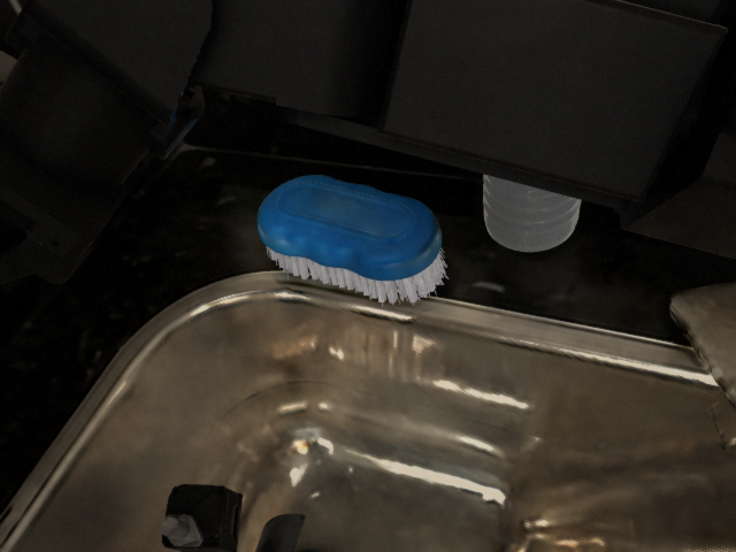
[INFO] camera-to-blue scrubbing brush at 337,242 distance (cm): 39.1
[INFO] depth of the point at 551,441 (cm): 44.5
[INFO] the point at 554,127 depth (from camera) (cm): 21.7
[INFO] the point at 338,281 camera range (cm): 41.3
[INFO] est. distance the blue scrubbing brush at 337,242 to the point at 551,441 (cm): 21.1
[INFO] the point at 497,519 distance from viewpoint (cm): 49.8
